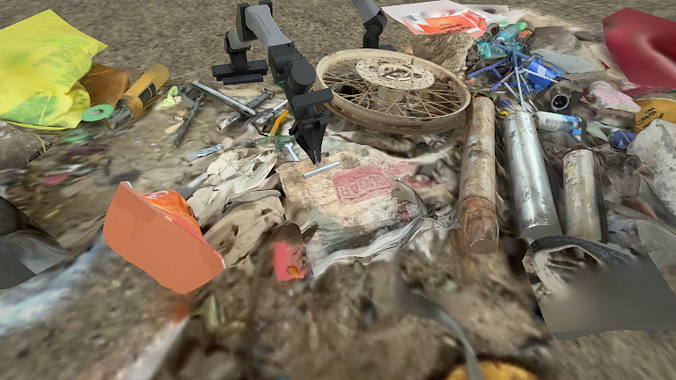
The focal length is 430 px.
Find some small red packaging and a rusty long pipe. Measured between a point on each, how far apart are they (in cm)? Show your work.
Small red packaging: at (291, 244), depth ≈ 100.2 cm
Rusty long pipe: at (478, 232), depth ≈ 96.4 cm
Offset in the image plane ≈ 42.2 cm
Depth offset = 100.2 − 96.4 = 3.8 cm
Total distance = √(offset in the image plane² + depth offset²) = √(42.2² + 3.8²) = 42.4 cm
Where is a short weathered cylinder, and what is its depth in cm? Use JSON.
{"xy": [584, 194], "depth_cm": 102.2}
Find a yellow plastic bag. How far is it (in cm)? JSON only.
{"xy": [52, 56], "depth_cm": 137.4}
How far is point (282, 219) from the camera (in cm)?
102.4
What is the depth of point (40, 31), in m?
1.553
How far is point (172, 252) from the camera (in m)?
0.799
